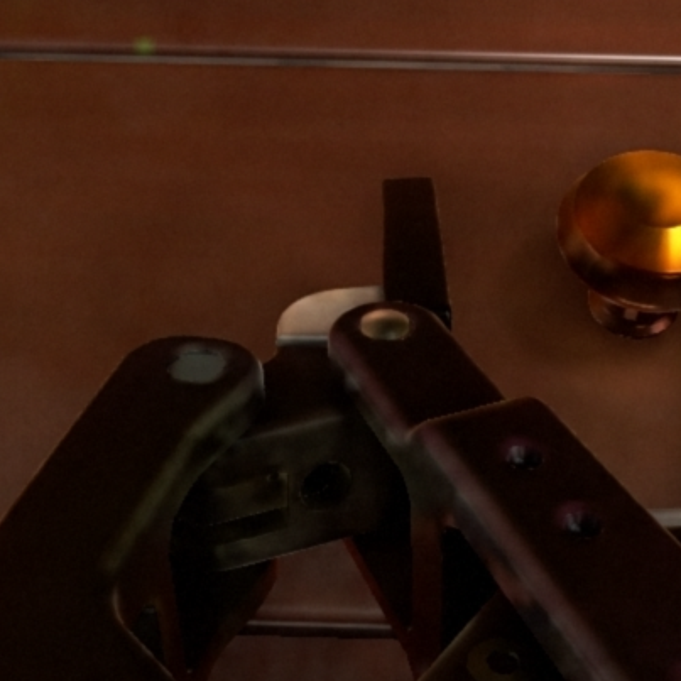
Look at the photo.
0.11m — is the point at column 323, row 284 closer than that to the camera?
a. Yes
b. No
b.
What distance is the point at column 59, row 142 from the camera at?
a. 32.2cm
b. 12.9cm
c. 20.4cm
c.
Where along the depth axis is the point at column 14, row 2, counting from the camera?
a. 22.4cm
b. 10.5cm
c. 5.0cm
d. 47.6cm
a.
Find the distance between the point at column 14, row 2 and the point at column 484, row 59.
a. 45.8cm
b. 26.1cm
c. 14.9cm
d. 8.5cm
d.
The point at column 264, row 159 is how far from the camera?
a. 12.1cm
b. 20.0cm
b.
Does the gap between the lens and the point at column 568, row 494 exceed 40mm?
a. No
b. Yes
b.
